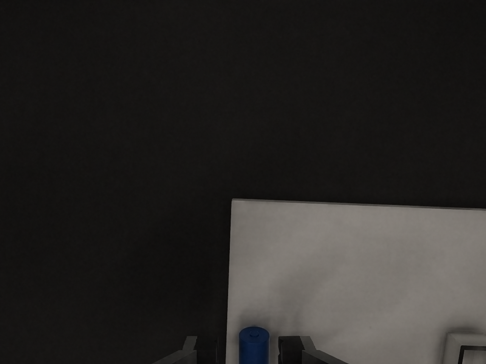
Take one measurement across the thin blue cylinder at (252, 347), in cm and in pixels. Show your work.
True size ≈ 1.5 cm
Edge pixels: (238, 347), (269, 347)
Size in pixels = 269 - 238 = 31 px
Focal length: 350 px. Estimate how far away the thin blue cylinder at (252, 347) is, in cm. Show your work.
Depth = focal length × true size / size in pixels = 350 × 1.5 / 31 = 16.9 cm
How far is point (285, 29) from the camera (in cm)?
15.9
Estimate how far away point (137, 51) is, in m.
0.161
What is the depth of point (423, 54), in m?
0.161
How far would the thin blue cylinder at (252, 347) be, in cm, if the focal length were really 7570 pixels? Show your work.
Depth = focal length × true size / size in pixels = 7570 × 1.5 / 31 = 366.3 cm
